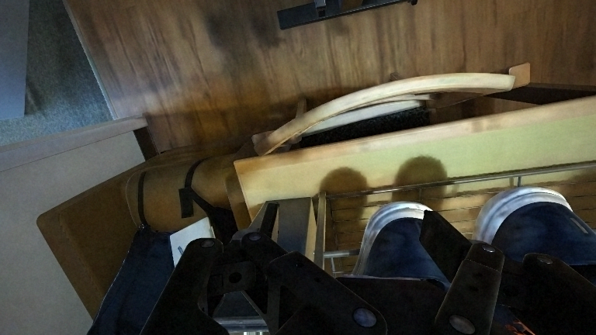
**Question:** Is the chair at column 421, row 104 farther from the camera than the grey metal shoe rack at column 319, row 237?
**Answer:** yes

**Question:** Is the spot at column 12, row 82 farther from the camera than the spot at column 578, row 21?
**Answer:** yes

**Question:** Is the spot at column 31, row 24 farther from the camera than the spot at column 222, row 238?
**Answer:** yes

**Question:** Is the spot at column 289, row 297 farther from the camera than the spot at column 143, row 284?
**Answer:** no

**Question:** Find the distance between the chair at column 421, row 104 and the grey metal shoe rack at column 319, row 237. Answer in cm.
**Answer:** 59.2 cm

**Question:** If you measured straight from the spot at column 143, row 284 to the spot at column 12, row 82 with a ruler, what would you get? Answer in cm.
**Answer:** 131.7 cm

